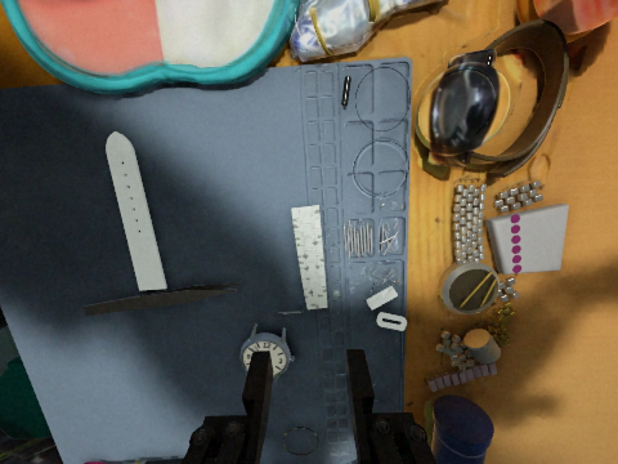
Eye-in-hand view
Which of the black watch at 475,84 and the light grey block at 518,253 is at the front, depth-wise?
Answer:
The black watch
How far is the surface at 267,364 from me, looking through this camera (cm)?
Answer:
10.8 cm
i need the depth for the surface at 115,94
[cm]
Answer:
15.5 cm
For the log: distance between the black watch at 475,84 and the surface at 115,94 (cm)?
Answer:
19.3 cm
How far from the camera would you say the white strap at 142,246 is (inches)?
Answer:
6.9 in
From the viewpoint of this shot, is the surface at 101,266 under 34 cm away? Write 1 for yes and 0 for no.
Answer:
1
